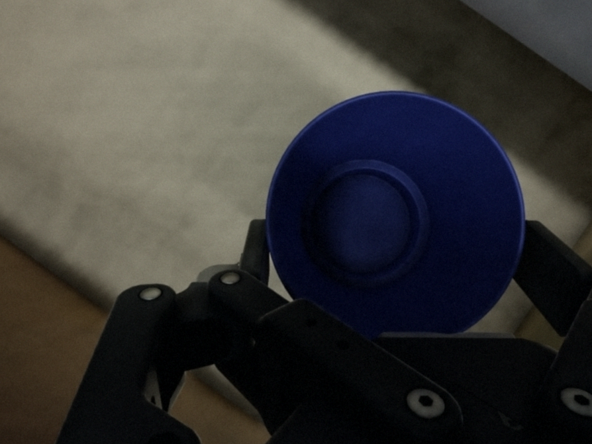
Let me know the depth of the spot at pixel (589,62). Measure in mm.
107 millimetres, roughly.
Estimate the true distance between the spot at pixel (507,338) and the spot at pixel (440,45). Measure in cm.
Approximately 20 centimetres.
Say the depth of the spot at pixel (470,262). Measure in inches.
Approximately 6 inches.
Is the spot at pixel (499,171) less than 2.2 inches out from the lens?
No.
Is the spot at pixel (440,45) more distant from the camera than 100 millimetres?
Yes.
